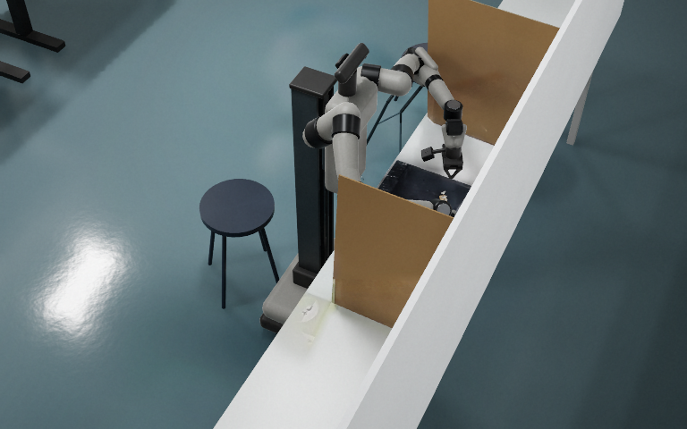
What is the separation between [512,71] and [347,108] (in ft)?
2.477

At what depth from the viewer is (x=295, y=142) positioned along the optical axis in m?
3.230

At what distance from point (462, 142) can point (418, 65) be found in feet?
1.118

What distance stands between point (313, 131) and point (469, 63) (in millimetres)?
745

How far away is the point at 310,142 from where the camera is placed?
2975mm

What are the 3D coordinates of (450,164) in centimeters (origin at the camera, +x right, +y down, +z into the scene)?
(36.9, -17.2, 320.7)

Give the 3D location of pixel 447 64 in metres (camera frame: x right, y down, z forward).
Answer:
(0.383, -0.551, 3.412)

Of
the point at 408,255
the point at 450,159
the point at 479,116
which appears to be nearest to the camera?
the point at 408,255

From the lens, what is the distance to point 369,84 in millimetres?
3046

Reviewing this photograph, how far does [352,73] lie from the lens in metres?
2.904

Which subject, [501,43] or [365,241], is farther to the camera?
[501,43]

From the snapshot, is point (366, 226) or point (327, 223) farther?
point (327, 223)

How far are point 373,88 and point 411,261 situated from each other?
2.161ft

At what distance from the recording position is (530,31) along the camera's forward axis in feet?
10.277

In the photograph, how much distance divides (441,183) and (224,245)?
0.924 meters

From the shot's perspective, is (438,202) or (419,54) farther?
(419,54)

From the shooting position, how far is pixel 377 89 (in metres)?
3.139

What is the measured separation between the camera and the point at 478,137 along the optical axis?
11.721ft

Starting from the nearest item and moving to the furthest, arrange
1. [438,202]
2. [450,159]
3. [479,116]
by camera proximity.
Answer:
1. [438,202]
2. [450,159]
3. [479,116]

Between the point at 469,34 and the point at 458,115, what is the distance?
31.3cm

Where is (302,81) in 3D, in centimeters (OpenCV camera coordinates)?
(-13.4, -43.7, 305.1)

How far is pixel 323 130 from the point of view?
2919mm

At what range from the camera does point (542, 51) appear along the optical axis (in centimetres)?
316.2
